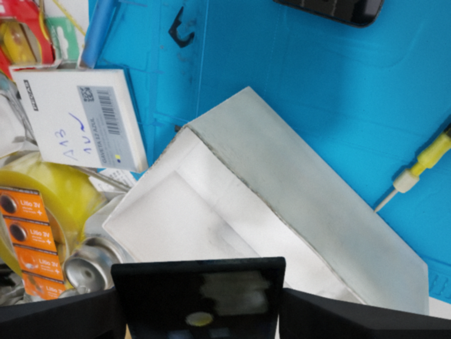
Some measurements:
To center on the blue handled brush, the arm must translate left.
Measured in the wrist cam image, the blue handled brush's vertical distance from the end effector's aim line is 10.8 cm up.
The black flex cable scrap is at a depth of 29.6 cm.
The Euclidean distance from the gripper fingertips to the yellow screwdriver is 18.2 cm.
Compared with the jaws, the black flex cable scrap is off to the left.
